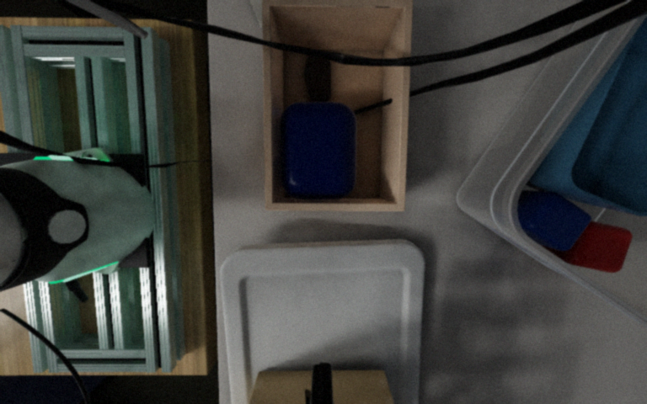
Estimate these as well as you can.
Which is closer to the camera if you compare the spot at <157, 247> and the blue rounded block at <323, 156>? The blue rounded block at <323, 156>
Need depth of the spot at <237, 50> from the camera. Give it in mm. 232 millimeters
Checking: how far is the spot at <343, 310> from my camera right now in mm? 240 millimeters
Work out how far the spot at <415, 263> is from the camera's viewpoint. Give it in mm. 237 millimeters
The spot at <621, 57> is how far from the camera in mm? 157 millimeters
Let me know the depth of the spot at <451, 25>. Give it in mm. 232 millimeters
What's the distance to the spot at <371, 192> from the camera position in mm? 240 millimeters
